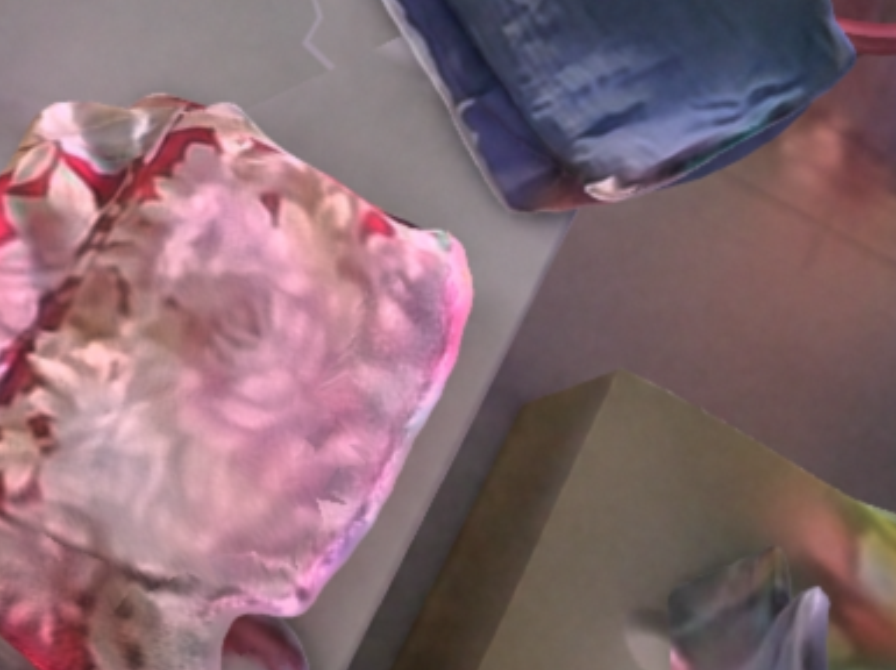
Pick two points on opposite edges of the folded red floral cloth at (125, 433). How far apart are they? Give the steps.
True span ≈ 25.9 cm
Opposite edges: (2, 637), (293, 155)
Span in the image = √((293 - 2)² + (637 - 155)²) = 563 px
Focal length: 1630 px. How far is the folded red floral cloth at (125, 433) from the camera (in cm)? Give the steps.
Distance from the camera = focal length × true span / span in the image = 1630 × 25.9 / 563 = 75.0 cm
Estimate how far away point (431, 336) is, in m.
0.838
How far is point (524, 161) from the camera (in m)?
0.953
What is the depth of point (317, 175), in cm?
83.3
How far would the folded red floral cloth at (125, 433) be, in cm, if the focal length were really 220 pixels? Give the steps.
Distance from the camera = focal length × true span / span in the image = 220 × 25.9 / 563 = 10.1 cm
